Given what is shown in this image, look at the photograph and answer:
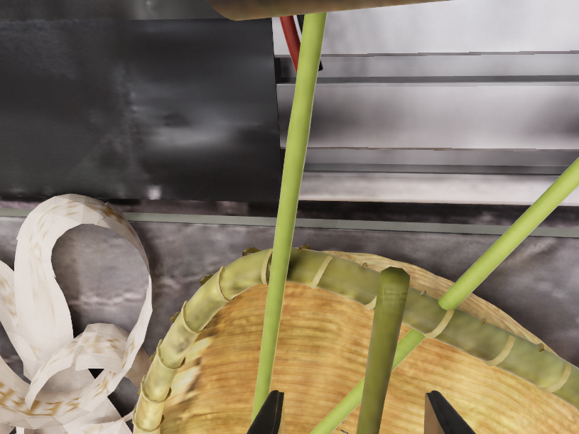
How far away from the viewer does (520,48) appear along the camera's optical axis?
180mm

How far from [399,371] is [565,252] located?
76mm

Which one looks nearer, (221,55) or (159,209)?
(221,55)

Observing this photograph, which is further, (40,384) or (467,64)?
(40,384)

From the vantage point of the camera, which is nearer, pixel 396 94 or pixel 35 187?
pixel 396 94

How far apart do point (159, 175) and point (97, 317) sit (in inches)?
2.89

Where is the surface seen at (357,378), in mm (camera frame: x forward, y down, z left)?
(239, 64, -27)

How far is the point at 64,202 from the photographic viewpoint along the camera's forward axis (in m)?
0.22

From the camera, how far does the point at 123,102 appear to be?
0.689 ft

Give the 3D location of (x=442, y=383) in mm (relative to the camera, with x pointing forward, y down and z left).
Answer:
(231, 64, -59)

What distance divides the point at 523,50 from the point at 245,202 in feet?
0.35

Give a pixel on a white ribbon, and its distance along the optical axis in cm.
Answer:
[37, 312], 24.5 cm

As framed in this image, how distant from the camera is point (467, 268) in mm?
213

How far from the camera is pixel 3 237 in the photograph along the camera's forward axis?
0.24 m

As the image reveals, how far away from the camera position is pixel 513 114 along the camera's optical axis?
18.8 centimetres

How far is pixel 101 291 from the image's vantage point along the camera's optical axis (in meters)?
0.25

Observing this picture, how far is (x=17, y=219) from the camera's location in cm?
23.9

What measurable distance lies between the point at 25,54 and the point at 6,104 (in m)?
0.02
